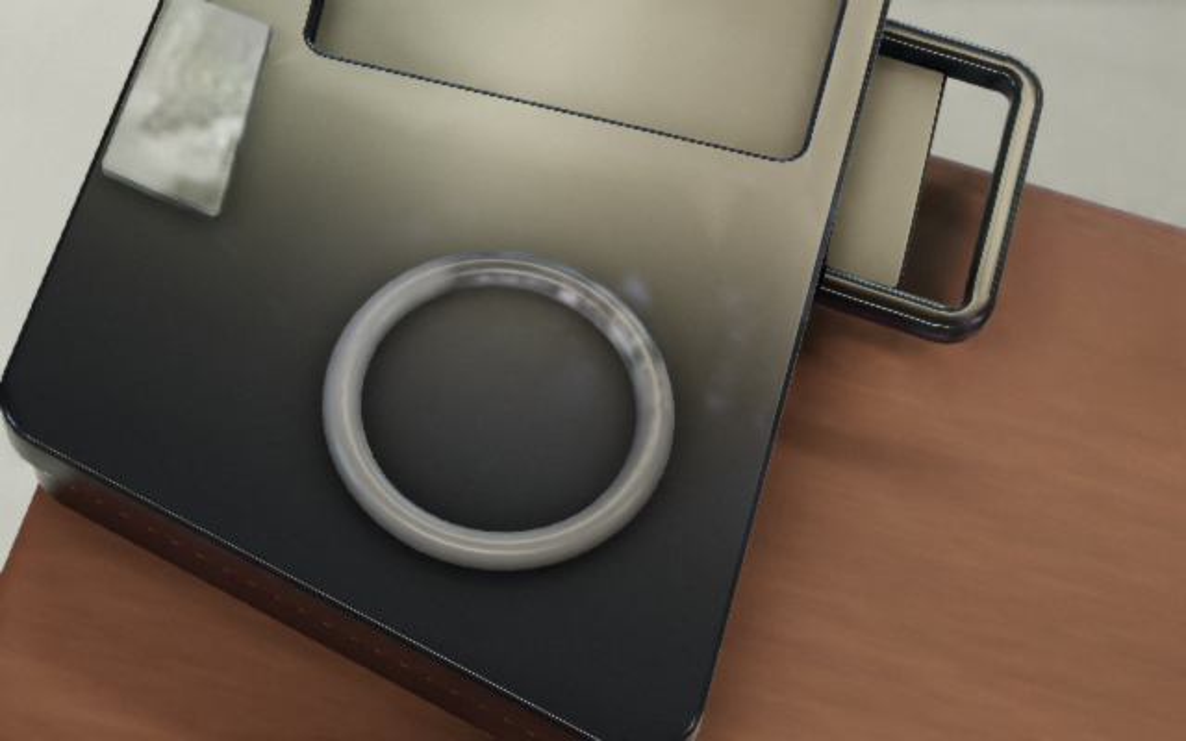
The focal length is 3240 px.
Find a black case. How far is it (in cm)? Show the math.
Location: (553, 384)
Endpoints: (107, 124), (783, 407)
Apparent size = √((783 - 107)² + (407 - 124)²) = 733 px
Actual size ≈ 17.6 cm
Depth = focal length · actual size / apparent size = 3240 · 17.6 / 733 = 77.8 cm
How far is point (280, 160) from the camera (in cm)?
78.0
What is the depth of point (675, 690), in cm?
72.7
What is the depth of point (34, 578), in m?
0.777
